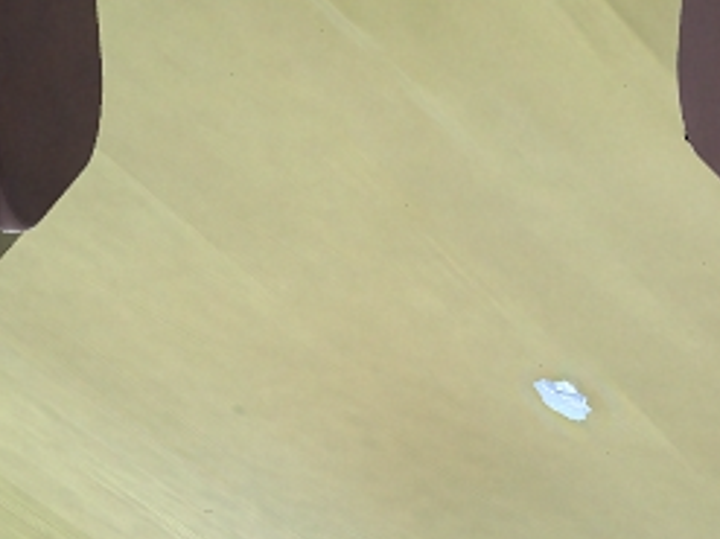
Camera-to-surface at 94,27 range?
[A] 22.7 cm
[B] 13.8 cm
B
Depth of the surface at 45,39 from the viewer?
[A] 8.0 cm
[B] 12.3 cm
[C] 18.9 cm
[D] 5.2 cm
B
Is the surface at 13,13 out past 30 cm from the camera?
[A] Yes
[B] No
B
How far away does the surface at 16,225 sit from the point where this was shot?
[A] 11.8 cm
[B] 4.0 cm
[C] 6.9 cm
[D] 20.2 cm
A
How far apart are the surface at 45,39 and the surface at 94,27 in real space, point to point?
1.5 cm.
